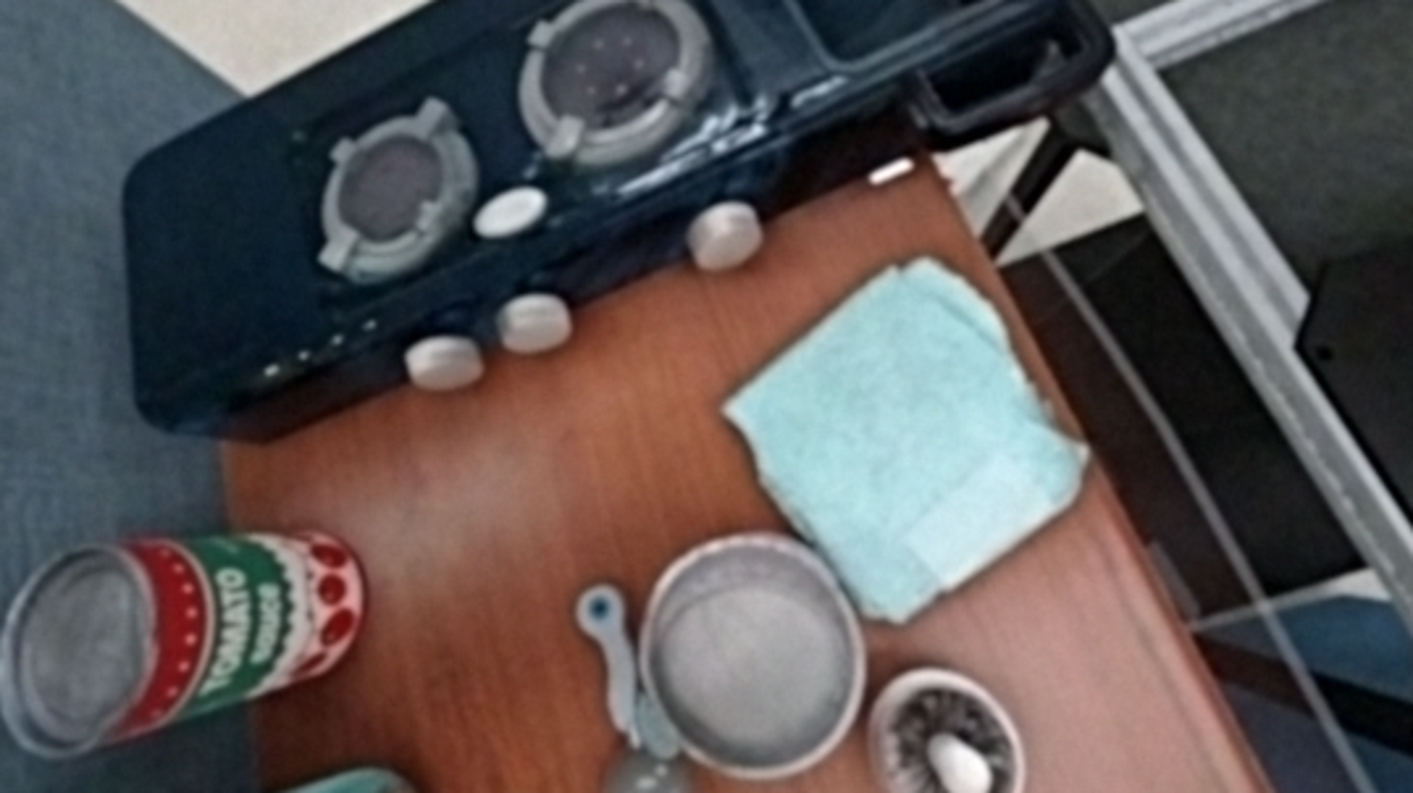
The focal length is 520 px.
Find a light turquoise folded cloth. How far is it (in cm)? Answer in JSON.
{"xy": [902, 442], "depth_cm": 19.8}
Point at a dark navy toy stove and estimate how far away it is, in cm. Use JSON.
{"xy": [849, 3], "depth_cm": 23.4}
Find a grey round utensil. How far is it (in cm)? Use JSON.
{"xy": [647, 783], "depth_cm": 18.6}
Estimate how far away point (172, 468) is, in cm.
26.4
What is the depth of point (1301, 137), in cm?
23.5
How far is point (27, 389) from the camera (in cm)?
22.3
